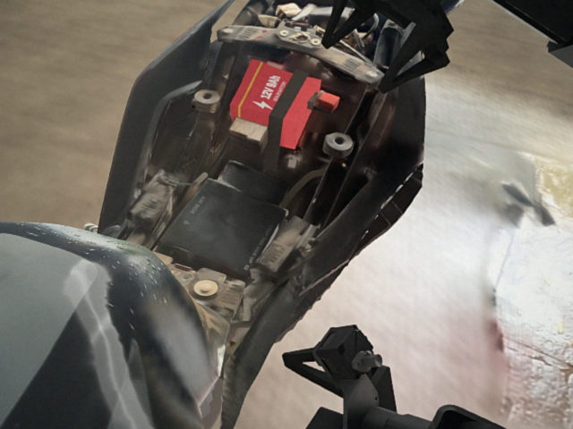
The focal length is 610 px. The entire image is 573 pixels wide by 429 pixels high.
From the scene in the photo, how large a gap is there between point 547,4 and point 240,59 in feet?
1.412

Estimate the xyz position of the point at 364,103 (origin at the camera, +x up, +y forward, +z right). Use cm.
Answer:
(14.6, 79.8, 10.2)

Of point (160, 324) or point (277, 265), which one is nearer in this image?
point (160, 324)

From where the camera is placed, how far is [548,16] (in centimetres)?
69.3

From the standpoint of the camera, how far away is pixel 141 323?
1.299ft

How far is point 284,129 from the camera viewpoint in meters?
0.829

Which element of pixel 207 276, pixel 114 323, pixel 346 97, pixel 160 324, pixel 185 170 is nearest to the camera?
pixel 114 323

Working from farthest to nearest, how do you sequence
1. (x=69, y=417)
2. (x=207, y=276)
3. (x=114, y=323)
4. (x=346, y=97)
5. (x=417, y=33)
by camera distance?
(x=346, y=97)
(x=207, y=276)
(x=417, y=33)
(x=114, y=323)
(x=69, y=417)

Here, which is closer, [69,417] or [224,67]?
[69,417]

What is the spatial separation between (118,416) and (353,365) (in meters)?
0.137

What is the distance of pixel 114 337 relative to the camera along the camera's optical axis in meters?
0.353

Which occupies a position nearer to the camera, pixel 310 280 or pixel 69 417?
pixel 69 417

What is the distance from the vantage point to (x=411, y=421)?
0.397 m

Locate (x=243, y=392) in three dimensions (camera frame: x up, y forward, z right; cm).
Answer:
(-17.0, 58.3, -4.1)

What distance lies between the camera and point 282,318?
0.664m

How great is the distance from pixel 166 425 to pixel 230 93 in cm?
61.6

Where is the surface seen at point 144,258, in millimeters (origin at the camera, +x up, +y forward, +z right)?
(-32, 447, -104)

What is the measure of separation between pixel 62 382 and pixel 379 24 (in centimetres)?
74.8

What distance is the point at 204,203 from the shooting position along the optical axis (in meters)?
0.775

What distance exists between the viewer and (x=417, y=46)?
61.4 centimetres

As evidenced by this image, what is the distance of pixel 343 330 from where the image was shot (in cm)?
38.3

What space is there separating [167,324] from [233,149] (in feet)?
1.504

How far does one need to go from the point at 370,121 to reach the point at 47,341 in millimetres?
555
